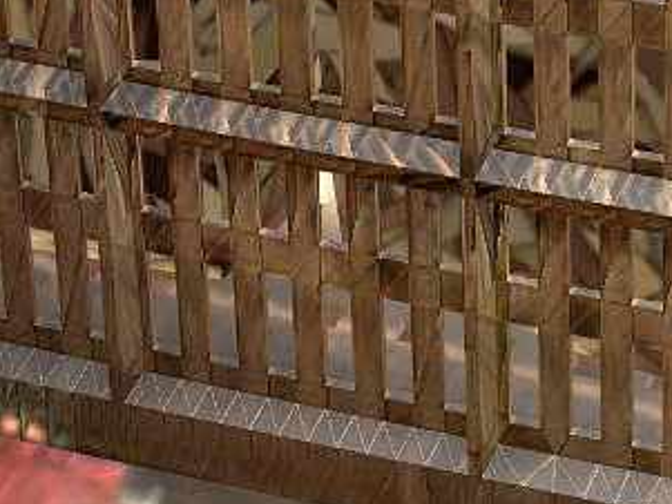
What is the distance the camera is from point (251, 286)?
81.2 centimetres

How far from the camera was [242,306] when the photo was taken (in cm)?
81.7

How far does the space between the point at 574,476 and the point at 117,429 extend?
107mm

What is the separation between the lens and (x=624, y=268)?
2.530 feet

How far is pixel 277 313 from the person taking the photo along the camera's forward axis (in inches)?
33.88

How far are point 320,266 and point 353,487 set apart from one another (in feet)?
0.17

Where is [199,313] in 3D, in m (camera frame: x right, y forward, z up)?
(-0.030, 0.822, -0.014)

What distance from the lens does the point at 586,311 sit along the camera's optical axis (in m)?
0.78

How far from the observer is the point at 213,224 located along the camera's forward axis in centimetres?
80.7

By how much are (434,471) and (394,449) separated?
0.01m

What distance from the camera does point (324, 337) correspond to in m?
0.81

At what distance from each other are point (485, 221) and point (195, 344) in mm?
89

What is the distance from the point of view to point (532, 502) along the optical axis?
0.80 metres

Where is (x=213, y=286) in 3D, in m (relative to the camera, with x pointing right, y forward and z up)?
(-0.029, 0.870, -0.008)

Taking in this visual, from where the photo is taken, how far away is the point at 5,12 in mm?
795

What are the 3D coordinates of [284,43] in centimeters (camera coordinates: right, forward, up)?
(-1.1, 77.1, 4.4)
